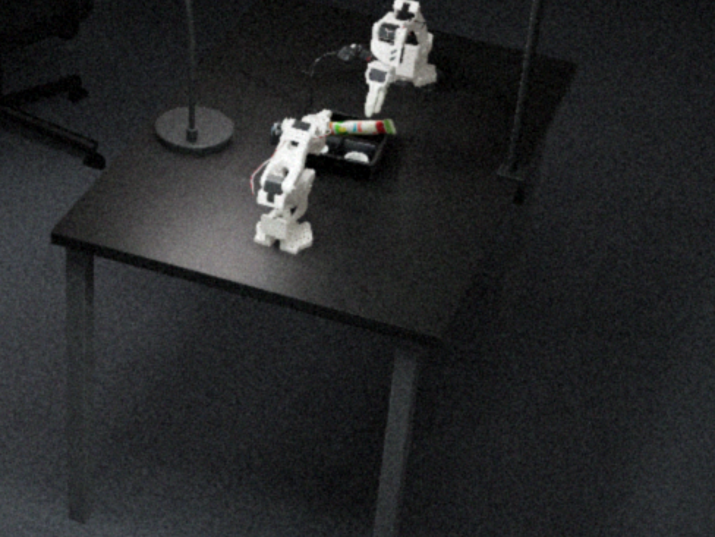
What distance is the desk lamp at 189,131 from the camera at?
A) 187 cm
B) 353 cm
B
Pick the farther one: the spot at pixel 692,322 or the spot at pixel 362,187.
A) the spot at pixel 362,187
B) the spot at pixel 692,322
B
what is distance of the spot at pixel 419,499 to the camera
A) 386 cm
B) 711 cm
A
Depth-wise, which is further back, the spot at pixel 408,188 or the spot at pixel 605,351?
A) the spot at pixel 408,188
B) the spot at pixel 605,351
B
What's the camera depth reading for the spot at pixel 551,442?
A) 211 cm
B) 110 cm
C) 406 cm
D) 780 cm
C
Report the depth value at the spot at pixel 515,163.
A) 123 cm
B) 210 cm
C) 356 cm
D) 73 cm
C
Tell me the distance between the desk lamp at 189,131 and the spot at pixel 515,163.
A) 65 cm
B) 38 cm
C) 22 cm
A
